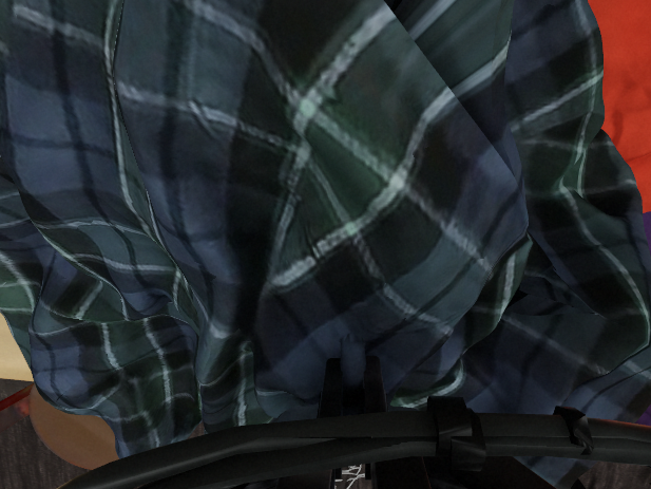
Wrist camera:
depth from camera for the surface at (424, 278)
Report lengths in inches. 4.0 inches
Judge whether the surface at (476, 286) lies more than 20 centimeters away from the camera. no
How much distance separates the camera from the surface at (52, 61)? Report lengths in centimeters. 12.2 centimeters
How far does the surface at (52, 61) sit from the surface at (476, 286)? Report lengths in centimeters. 16.0 centimeters
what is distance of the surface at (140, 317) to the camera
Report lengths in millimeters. 224 millimeters
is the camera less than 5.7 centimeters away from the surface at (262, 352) no
